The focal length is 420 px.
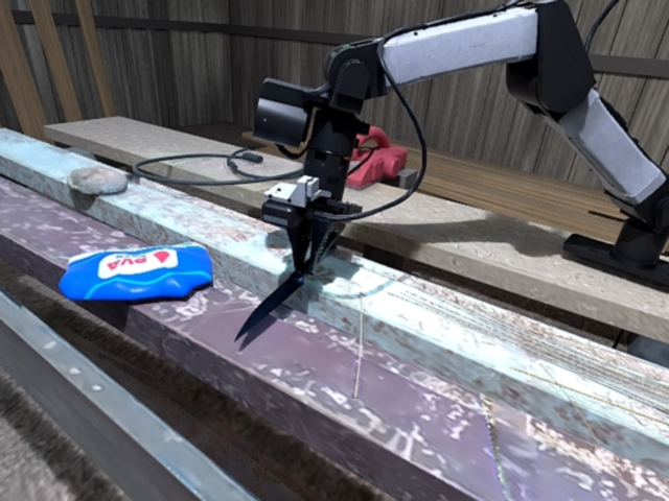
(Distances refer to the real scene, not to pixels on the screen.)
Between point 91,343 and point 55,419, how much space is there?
2.162ft

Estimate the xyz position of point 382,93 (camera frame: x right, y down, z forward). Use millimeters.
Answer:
(55, -182, 491)

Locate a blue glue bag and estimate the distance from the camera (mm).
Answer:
(117,282), 505 mm

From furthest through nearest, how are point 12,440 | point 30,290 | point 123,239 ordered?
1. point 30,290
2. point 12,440
3. point 123,239

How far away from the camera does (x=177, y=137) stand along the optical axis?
1.306 metres

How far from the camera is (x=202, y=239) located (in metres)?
0.682

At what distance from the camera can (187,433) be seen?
0.882 meters

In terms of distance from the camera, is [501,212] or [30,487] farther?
[501,212]

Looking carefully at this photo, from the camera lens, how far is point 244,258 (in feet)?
2.090

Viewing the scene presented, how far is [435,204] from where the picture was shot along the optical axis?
3.067 ft

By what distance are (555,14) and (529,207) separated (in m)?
1.493

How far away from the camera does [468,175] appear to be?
6.957ft

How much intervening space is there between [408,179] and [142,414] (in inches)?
34.11

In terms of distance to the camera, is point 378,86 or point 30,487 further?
point 30,487

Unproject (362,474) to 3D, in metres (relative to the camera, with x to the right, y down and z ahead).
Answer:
(0.025, 0.205, 0.389)

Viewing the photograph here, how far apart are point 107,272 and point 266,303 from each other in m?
0.202

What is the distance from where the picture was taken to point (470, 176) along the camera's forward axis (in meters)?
2.115

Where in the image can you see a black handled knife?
(297, 278)

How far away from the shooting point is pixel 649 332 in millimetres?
610
